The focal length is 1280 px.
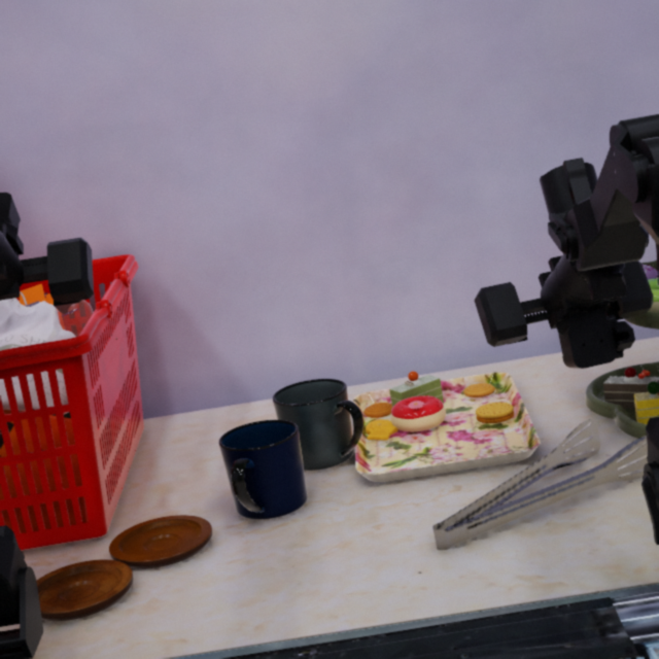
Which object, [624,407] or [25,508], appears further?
[624,407]

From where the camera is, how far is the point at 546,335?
183.4cm

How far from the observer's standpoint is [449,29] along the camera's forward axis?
1.721 meters

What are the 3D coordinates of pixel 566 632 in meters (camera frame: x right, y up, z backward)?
(0.200, -0.256, -1.081)

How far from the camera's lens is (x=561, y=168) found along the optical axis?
1290mm

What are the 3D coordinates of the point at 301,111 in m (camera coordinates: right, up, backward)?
(-0.039, 0.298, -1.749)

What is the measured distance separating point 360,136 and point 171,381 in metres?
0.445

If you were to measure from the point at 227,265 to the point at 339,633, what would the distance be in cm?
76.2

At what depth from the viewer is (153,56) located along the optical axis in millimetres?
1728

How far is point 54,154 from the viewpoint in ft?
5.783

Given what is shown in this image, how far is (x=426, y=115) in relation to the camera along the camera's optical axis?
1751 mm

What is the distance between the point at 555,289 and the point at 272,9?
2.079ft

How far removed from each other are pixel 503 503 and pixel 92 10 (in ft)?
2.851

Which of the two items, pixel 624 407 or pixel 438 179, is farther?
pixel 438 179

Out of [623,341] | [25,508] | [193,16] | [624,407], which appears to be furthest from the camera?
[193,16]

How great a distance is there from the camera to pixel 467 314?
1825 millimetres

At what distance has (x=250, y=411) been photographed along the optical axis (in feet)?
5.890
